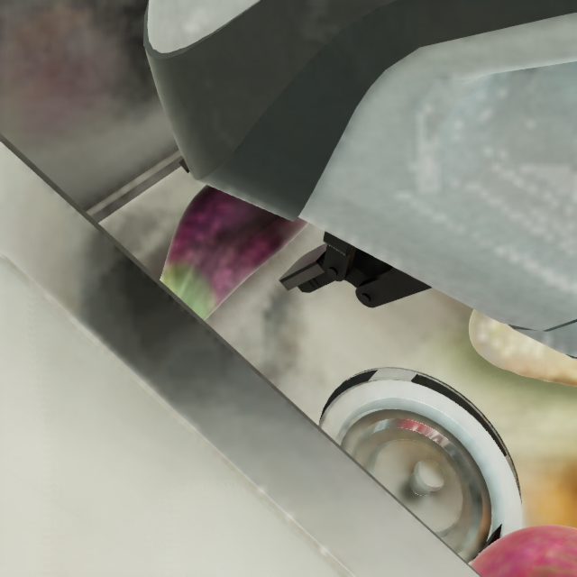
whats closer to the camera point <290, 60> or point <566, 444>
point <290, 60>
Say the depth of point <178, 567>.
215 mm
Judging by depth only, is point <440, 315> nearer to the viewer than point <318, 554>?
no
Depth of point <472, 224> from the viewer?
226 mm
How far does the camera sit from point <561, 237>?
228 mm
